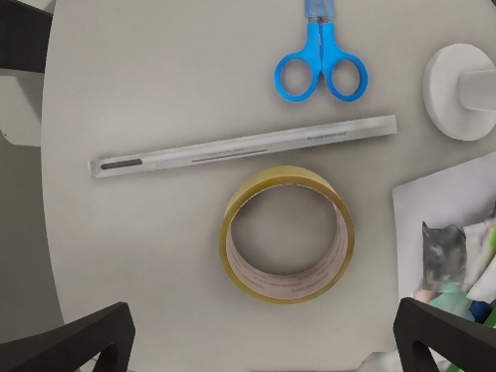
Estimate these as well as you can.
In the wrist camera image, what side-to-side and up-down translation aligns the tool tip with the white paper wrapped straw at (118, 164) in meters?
0.099 m left / 0.024 m up.
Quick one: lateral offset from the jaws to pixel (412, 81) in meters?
0.106 m right.
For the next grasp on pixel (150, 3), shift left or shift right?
Left.
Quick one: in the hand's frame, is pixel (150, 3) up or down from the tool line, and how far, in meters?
0.137 m up.
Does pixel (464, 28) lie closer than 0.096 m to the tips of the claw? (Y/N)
N.
